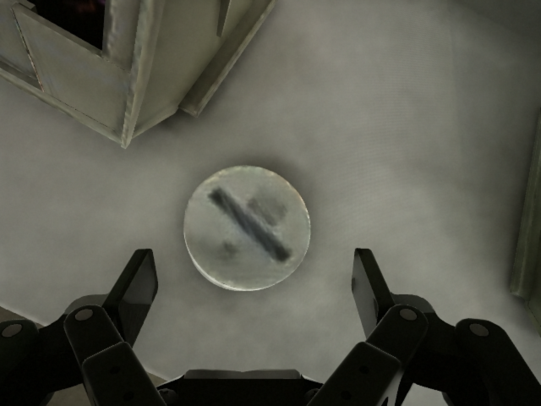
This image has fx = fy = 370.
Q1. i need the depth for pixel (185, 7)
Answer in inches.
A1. 6.4

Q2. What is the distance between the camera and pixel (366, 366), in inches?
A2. 3.5

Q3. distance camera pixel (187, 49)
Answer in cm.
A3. 18.9

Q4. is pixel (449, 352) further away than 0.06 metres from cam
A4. Yep

